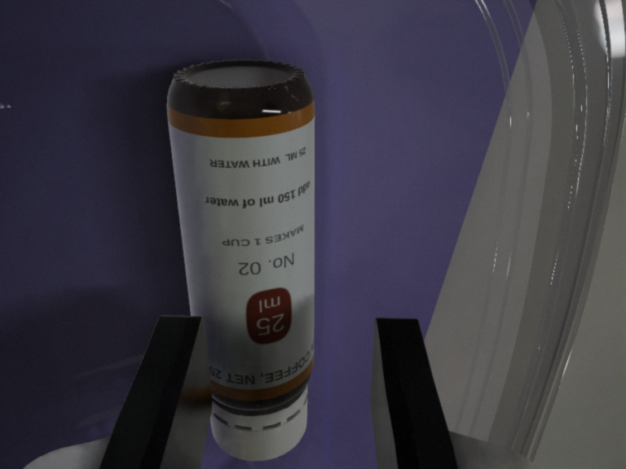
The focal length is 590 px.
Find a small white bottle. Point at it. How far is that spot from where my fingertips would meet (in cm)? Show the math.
Where the fingertips would meet: at (290, 359), depth ~ 10.5 cm
Small white bottle: at (225, 226), depth ~ 9.5 cm
Ahead = object depth - fingertip depth = 9.5 - 10.5 = -1.0 cm
Right of the fingertips ~ -1.0 cm
Down from the fingertips ~ -2.3 cm
Total distance = sqrt(ahead**2 + right**2 + down**2) = sqrt((-1.0)**2 + (-1.0)**2 + (-2.3)**2) = 2.7 cm
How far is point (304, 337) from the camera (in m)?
0.112
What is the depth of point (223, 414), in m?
0.118
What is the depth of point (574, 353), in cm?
23.2
